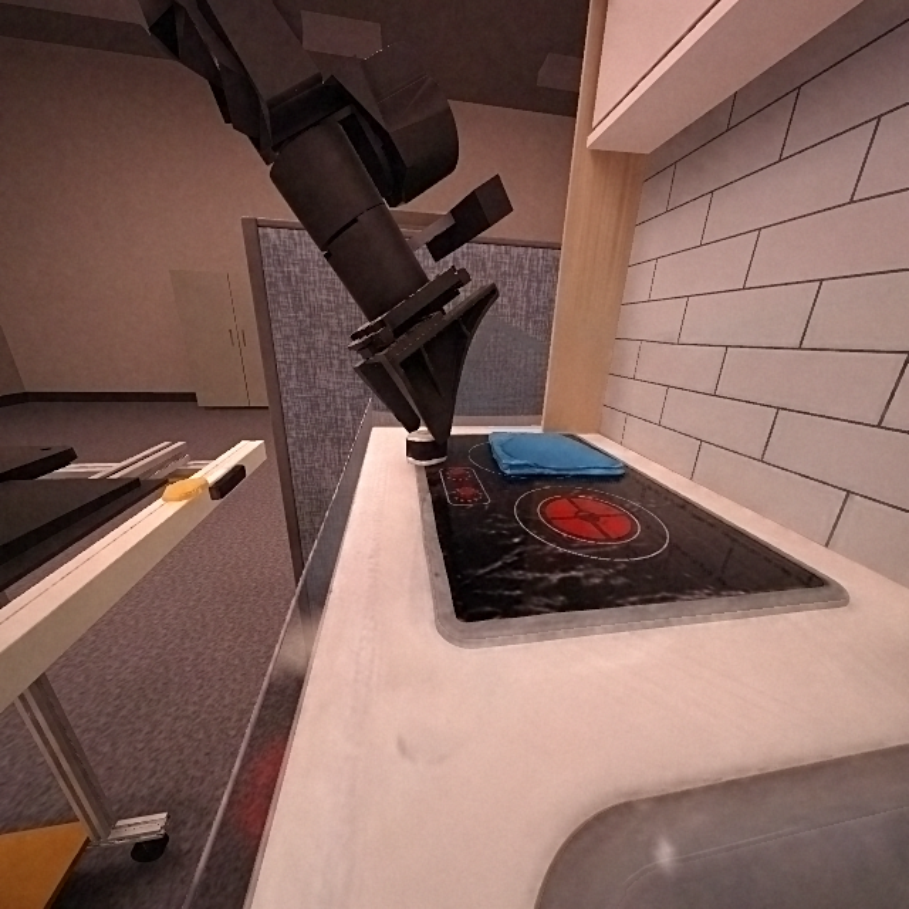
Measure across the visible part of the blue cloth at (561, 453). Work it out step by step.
Actual size ≈ 10.2 cm
Edge pixels: (492, 452), (605, 454)
Size in the image = √((605 − 492)² + (454 − 452)²) = 113 px
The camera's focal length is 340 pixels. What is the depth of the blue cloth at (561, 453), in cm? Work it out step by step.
Distance from the camera = focal length × actual size / size in the image = 340 × 10.2 / 113 = 30.7 cm
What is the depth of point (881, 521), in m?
0.178
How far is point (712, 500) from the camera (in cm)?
25.6
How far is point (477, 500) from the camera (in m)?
0.236
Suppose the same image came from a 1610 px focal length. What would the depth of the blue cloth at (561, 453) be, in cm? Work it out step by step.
Distance from the camera = focal length × actual size / size in the image = 1610 × 10.2 / 113 = 145.3 cm
